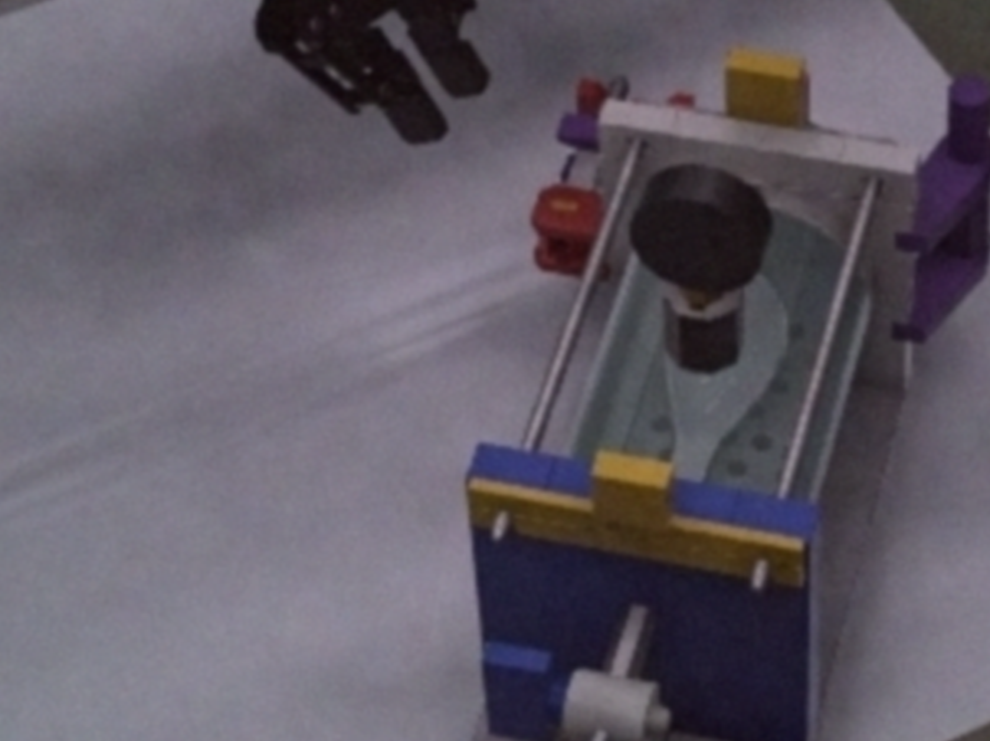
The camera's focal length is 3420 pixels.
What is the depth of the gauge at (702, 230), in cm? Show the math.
Actual size ~ 4.6 cm
Edge pixels: (645, 181), (755, 275)
Size in pixels = sqrt((755 - 645)**2 + (275 - 181)**2) = 145 px
Distance = focal length * actual size / size in pixels = 3420 * 4.6 / 145 = 108.5 cm
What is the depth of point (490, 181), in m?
1.359
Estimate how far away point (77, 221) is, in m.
1.351
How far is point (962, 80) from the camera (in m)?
1.200
